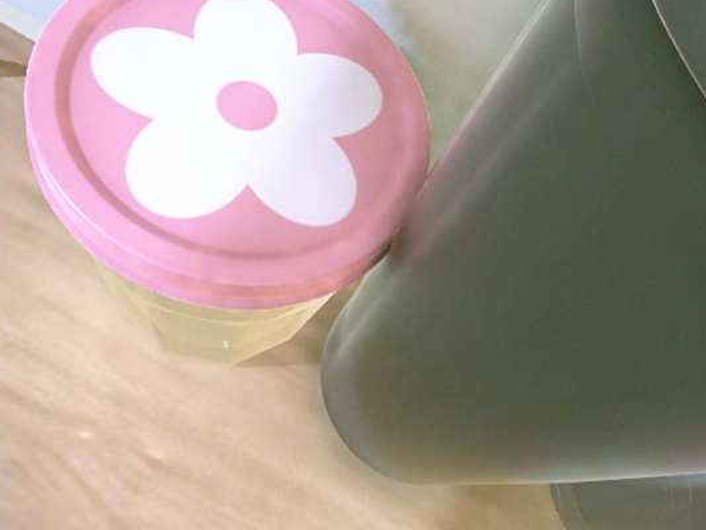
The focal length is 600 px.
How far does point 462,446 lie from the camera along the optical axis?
4.78 inches

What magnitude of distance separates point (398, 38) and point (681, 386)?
12.5 centimetres

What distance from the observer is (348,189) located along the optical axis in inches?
5.01

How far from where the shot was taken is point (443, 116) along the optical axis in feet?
0.59

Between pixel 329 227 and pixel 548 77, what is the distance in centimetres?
6.0

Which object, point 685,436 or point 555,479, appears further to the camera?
point 555,479

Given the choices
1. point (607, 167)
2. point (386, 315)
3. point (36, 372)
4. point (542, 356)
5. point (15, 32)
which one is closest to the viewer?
point (607, 167)

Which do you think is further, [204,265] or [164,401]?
[164,401]

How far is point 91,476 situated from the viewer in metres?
0.18

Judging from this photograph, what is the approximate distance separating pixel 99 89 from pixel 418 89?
6.9cm

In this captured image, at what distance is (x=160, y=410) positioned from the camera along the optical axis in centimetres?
19.0

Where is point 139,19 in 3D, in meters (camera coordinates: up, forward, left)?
(0.052, 0.130, 0.045)

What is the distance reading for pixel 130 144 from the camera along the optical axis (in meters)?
0.12

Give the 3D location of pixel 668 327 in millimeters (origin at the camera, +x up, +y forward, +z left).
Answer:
(-6, 62, -33)

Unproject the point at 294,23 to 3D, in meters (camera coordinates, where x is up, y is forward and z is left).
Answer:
(0.056, 0.141, 0.014)

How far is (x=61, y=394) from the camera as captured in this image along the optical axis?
0.605ft

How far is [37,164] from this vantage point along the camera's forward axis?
0.12 m

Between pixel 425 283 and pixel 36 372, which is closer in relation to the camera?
pixel 425 283

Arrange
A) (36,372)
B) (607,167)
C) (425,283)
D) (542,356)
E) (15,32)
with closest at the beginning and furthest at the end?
(607,167) → (542,356) → (425,283) → (36,372) → (15,32)

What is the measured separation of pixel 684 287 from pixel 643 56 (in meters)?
0.02

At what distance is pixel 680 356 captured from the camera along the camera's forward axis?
0.06 meters

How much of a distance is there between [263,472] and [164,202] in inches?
4.27

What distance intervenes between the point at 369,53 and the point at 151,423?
128mm
